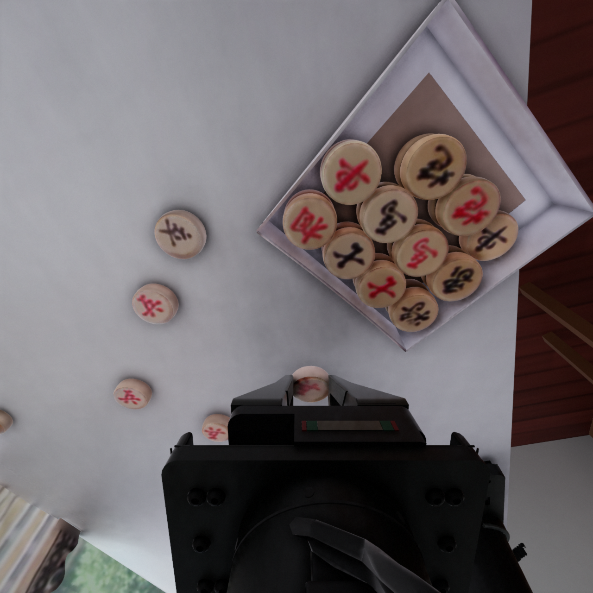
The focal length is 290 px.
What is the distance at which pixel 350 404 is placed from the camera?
0.12 meters

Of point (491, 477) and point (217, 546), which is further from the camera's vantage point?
point (491, 477)

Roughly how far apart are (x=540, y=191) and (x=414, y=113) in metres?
0.08

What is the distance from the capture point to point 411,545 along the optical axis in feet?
0.26

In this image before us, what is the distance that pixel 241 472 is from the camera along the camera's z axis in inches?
3.52

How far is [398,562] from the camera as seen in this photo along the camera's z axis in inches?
2.71

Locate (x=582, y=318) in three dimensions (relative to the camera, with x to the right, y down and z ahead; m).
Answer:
(0.774, 0.060, 0.782)

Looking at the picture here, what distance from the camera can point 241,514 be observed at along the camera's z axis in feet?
0.30

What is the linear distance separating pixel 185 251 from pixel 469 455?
0.507ft

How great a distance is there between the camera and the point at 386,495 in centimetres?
8.9

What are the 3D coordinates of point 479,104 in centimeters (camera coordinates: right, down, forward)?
(8.3, -8.6, 13.0)

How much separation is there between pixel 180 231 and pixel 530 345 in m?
1.36

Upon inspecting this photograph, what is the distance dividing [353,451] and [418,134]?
14.0 centimetres

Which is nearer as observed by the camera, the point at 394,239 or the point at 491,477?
the point at 394,239

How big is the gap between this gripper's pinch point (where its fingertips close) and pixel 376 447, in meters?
0.10

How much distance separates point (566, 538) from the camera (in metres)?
1.11

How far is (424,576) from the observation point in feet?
0.23

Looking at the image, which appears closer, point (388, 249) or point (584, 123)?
point (388, 249)

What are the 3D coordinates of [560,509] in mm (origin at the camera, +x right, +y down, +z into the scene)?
(1077, 869, 1177)

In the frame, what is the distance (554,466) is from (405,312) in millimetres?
1756

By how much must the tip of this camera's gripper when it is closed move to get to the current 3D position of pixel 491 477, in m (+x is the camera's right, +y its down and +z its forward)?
(0.162, 0.100, 0.060)

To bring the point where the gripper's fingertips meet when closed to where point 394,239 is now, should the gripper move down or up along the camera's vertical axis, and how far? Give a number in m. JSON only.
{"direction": "up", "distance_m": 0.086}

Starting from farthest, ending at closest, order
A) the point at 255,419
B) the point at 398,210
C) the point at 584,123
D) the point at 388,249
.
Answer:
the point at 584,123, the point at 388,249, the point at 398,210, the point at 255,419

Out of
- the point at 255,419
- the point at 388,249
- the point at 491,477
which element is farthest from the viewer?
the point at 491,477

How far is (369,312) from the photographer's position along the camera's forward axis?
17.2 centimetres

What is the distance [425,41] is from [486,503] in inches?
14.45

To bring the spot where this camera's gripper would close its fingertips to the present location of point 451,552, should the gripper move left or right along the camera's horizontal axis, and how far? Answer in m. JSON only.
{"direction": "right", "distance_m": 0.043}
